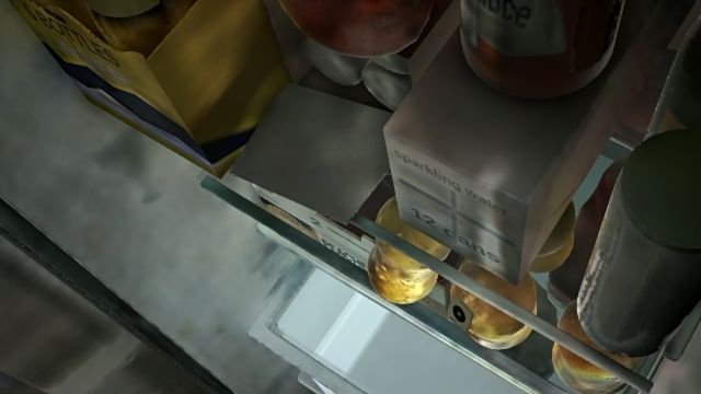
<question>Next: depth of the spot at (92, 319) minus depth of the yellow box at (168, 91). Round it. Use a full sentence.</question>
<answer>From the viewpoint, the spot at (92, 319) is farther than the yellow box at (168, 91) by approximately 35 centimetres.</answer>
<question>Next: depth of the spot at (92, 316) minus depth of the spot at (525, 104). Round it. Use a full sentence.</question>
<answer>From the viewpoint, the spot at (92, 316) is farther than the spot at (525, 104) by approximately 40 centimetres.</answer>
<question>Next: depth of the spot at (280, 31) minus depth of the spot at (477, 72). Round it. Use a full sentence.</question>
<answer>From the viewpoint, the spot at (280, 31) is farther than the spot at (477, 72) by approximately 10 centimetres.</answer>
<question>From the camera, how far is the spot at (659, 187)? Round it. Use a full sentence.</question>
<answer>The distance between the lens and the spot at (659, 187) is 34 centimetres.</answer>
